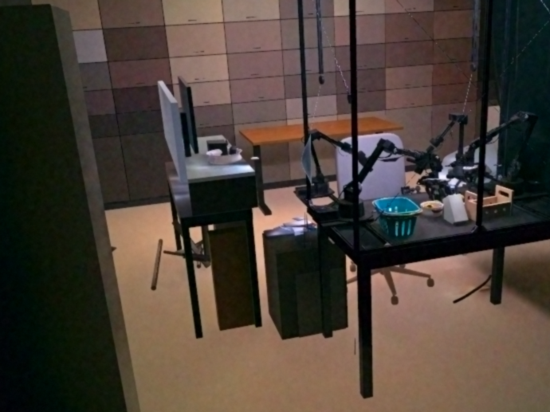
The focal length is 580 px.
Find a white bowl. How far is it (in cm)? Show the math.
Position in the image: (231, 158)
Edges: (208, 157), (240, 155)
Size in pixels = √((240 - 208)² + (157 - 155)²) = 32 px
Actual size ≈ 18.7 cm
Distance from the camera = focal length × actual size / size in pixels = 580 × 18.7 / 32 = 338.9 cm
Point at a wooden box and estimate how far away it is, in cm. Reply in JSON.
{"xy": [499, 205], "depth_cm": 286.2}
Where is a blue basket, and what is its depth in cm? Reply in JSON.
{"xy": [404, 202], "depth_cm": 285.8}
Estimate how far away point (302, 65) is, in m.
2.95
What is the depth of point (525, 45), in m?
3.11
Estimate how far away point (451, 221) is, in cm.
283.4
